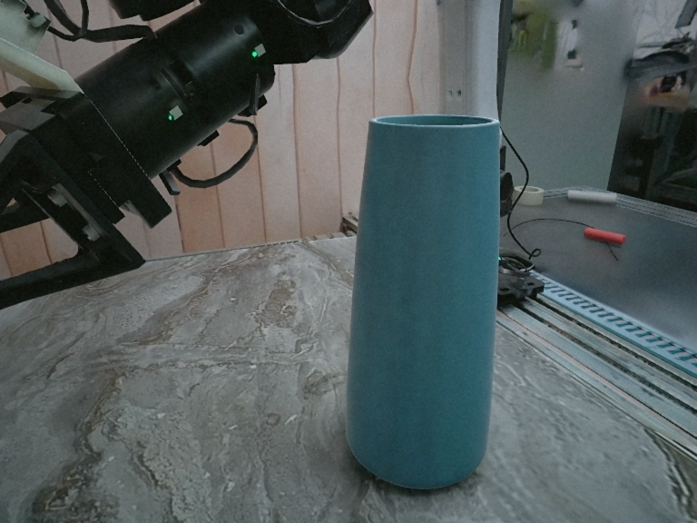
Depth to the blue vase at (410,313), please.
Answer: 24.9 cm.
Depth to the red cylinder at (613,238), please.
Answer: 69.6 cm.
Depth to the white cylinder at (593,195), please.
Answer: 92.0 cm.
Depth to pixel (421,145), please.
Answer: 22.5 cm.
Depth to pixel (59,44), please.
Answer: 63.5 cm.
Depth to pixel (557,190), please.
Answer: 102.4 cm.
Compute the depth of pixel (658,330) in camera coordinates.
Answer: 47.2 cm.
